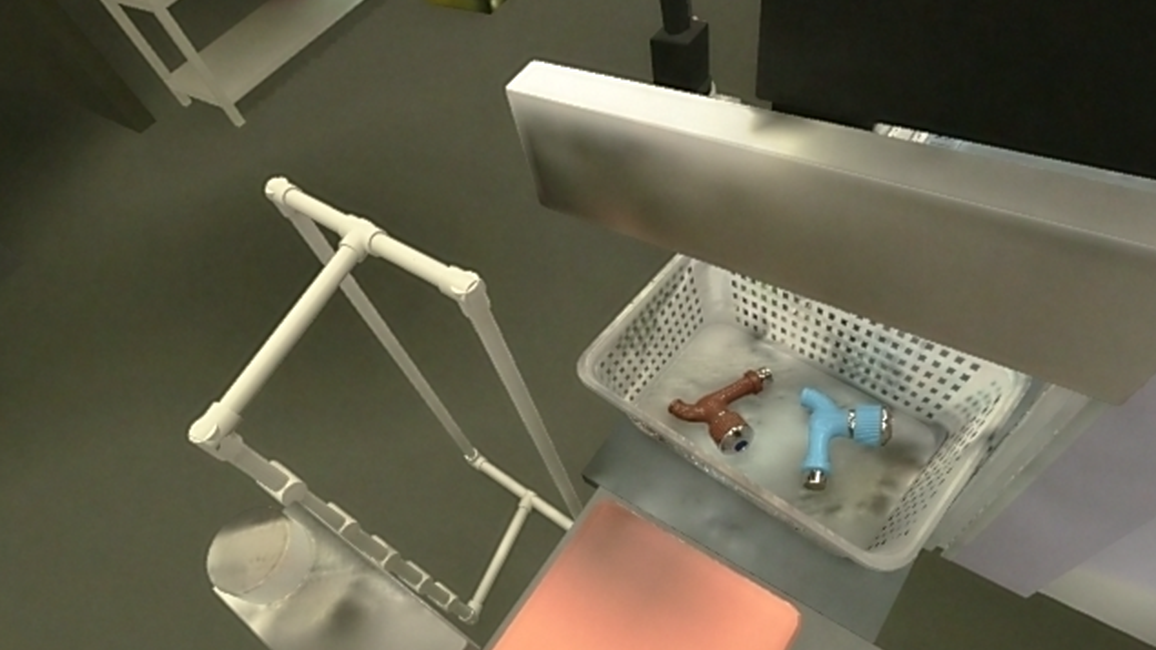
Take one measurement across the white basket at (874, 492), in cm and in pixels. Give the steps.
Physical size ≈ 32.8 cm
Edge pixels: (651, 282), (962, 486)
Apparent size = √((962 - 651)² + (486 - 282)²) = 372 px
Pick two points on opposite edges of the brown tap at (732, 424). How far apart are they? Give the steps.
Physical size ≈ 7.2 cm
Edge pixels: (718, 389), (743, 451)
Apparent size = √((743 - 718)² + (451 - 389)²) = 67 px
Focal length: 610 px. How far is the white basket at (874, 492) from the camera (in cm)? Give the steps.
Distance from the camera = focal length × physical size / apparent size = 610 × 32.8 / 372 = 53.8 cm
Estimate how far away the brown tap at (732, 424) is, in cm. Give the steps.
Distance from the camera = focal length × physical size / apparent size = 610 × 7.2 / 67 = 65.6 cm
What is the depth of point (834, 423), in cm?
59.3
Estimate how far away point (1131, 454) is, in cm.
38.3
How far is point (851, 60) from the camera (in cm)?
24.5
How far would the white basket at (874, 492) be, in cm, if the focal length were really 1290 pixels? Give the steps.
Distance from the camera = focal length × physical size / apparent size = 1290 × 32.8 / 372 = 113.7 cm
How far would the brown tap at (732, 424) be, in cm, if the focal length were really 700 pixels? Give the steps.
Distance from the camera = focal length × physical size / apparent size = 700 × 7.2 / 67 = 75.2 cm
